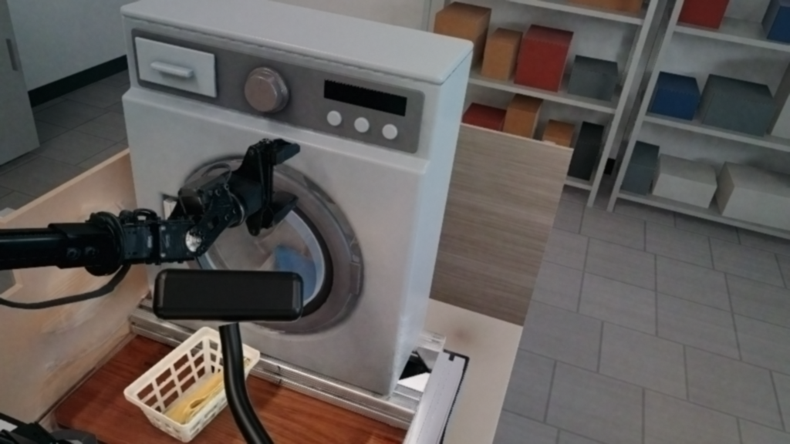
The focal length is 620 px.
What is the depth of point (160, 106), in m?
0.714
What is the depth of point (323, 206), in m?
0.700
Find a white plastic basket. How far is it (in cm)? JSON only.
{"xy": [178, 352], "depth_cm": 82.8}
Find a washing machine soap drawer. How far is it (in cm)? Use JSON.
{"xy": [187, 61], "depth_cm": 68.2}
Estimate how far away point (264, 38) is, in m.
0.645
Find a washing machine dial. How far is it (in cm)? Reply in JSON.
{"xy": [261, 82], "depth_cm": 64.7}
